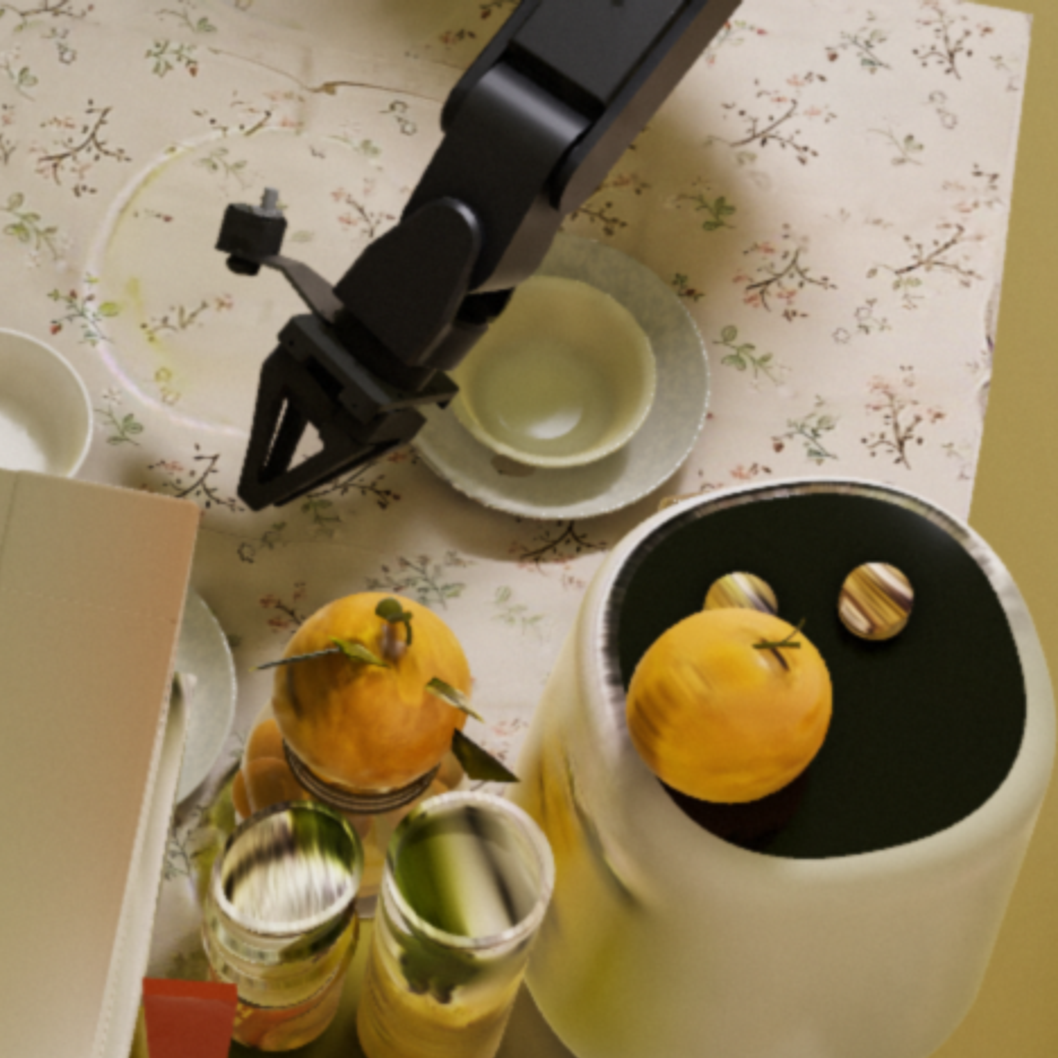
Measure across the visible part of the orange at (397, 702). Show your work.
True size ≈ 9.4 cm
Opposite edges: (291, 748), (470, 672)
Size in pixels = √((470 − 291)² + (748 − 672)²) = 194 px
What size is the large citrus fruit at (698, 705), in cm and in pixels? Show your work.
True size ≈ 9.5 cm
Opposite edges: (626, 705), (831, 705)
Size in pixels = 831 − 626 = 205 px
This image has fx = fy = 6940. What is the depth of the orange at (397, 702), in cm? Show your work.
Distance = focal length × true size ÷ size in pixels = 6940 × 9.4 ÷ 194 = 336.3 cm
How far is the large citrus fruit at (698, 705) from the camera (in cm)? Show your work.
Distance = focal length × true size ÷ size in pixels = 6940 × 9.5 ÷ 205 = 321.6 cm
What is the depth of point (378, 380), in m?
3.46
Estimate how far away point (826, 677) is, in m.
3.23
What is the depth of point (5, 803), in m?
2.87
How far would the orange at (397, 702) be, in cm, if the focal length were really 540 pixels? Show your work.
Distance = focal length × true size ÷ size in pixels = 540 × 9.4 ÷ 194 = 26.2 cm
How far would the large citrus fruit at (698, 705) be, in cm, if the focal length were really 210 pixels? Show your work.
Distance = focal length × true size ÷ size in pixels = 210 × 9.5 ÷ 205 = 9.7 cm
